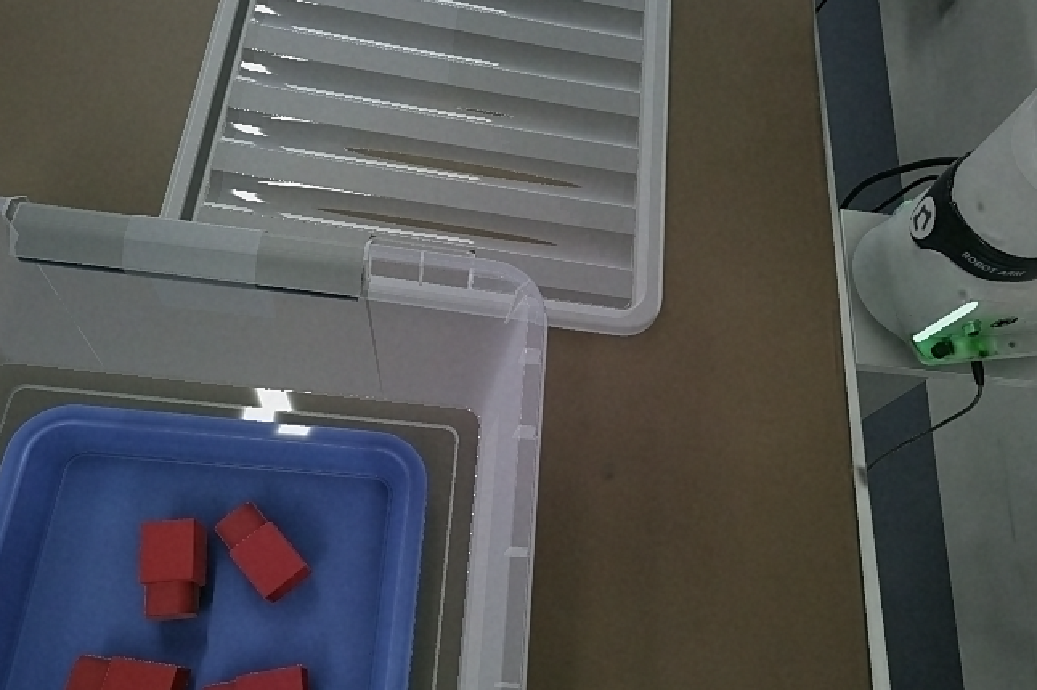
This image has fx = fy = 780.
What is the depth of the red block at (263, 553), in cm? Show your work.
True size: about 6.4 cm
Edges: (231, 513), (291, 588)
Size in the image = sqrt((291 - 231)^2 + (588 - 513)^2) = 96 px
Depth = focal length * true size / size in the image = 780 * 6.4 / 96 = 52.0 cm
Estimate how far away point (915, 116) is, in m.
1.685
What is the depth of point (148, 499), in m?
0.523
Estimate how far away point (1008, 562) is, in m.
1.278
